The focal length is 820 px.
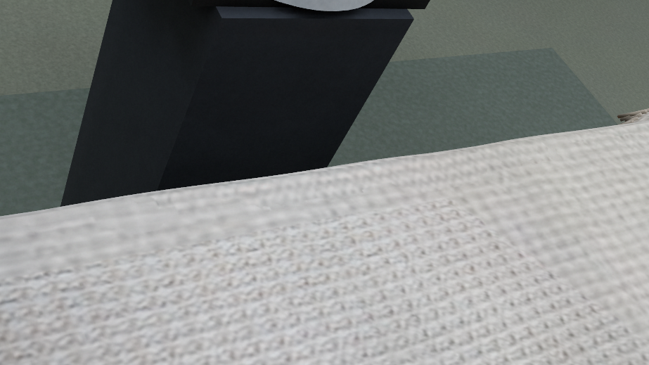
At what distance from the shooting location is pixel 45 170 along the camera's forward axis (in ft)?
4.066

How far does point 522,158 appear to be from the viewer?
0.478m

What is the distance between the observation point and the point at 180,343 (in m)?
0.316

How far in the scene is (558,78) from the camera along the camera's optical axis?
1.998m

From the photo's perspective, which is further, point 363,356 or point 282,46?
point 282,46

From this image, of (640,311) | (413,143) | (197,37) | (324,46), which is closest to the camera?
(640,311)

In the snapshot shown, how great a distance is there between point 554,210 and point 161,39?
268 millimetres

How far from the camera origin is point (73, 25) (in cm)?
146.6

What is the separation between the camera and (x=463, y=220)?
0.425m

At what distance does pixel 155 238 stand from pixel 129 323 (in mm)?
42

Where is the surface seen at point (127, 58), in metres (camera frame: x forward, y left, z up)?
(0.585, 0.141, 0.089)

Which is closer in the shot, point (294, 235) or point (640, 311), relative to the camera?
point (294, 235)

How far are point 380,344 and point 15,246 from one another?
155 mm

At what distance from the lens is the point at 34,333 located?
29.6cm

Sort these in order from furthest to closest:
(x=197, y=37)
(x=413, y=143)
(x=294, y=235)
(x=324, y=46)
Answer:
(x=413, y=143)
(x=324, y=46)
(x=197, y=37)
(x=294, y=235)

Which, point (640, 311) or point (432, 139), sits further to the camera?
point (432, 139)

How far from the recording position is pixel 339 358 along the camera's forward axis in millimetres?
340

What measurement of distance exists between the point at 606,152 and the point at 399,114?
1.154 metres

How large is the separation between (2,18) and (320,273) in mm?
1227

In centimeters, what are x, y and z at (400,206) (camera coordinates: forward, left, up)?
(41.3, -3.8, -1.2)

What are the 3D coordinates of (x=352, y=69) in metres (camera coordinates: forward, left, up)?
(0.550, -0.019, 0.076)

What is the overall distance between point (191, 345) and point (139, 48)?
30.1cm

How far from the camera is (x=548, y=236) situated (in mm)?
442
